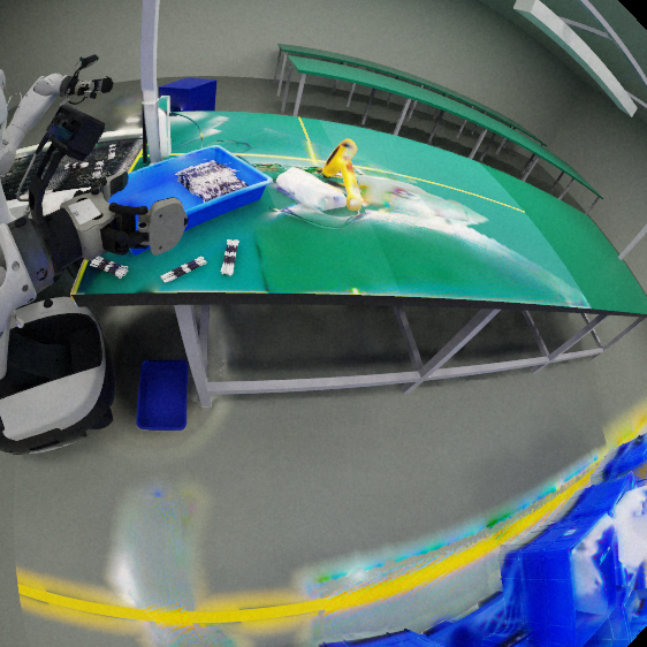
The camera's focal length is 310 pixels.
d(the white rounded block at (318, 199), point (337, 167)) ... 182 millimetres.
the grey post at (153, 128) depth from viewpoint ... 747 millimetres.
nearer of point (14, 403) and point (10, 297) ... Point (10, 297).
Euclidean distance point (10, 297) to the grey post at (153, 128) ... 879 millimetres.
